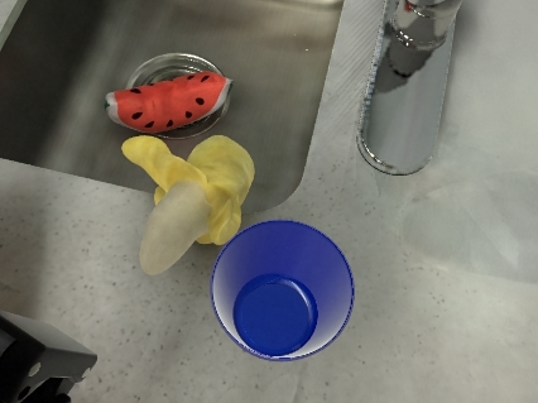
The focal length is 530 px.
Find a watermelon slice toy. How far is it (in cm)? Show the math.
Pixel: (163, 113)
Opposite edges: (111, 118), (230, 89)
Size in the image = √((230 - 111)² + (118 - 89)²) = 122 px
Real size ≈ 12.5 cm
Distance = focal length × real size / size in the image = 530 × 12.5 / 122 = 54.3 cm
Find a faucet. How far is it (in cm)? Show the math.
Pixel: (417, 68)
Opposite edges: (373, 50), (449, 62)
Size in the image = √((449 - 373)² + (62 - 50)²) = 77 px
Real size ≈ 6.1 cm
Distance = focal length × real size / size in the image = 530 × 6.1 / 77 = 42.0 cm
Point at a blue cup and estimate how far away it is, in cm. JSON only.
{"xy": [279, 276], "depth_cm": 34.9}
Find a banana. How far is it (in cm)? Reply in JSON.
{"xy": [222, 166], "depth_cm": 34.4}
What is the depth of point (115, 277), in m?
0.356
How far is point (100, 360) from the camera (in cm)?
33.5
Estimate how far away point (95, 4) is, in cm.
58.2
